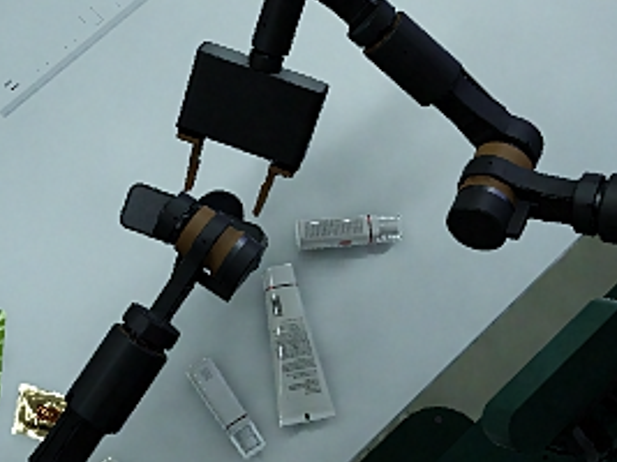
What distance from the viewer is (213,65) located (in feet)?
6.812

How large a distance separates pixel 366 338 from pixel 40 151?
1.433ft

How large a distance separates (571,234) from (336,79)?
0.335 m

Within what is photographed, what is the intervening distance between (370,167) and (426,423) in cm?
53.5

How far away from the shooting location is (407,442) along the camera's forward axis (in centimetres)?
269.5

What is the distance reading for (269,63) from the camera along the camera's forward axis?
2072 millimetres

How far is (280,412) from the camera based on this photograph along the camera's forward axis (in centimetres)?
217.8

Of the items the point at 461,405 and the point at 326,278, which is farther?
the point at 461,405

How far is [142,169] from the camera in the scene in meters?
2.286

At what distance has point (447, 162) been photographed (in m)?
2.311

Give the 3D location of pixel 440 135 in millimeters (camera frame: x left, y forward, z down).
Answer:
(-156, 2323, -114)

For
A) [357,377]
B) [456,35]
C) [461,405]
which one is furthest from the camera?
[461,405]

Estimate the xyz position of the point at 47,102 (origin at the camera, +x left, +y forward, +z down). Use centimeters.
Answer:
(30.5, 230.9, -15.0)

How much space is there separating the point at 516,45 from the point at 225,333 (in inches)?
20.02

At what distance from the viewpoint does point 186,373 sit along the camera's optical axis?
220.2cm

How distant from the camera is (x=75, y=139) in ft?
7.529
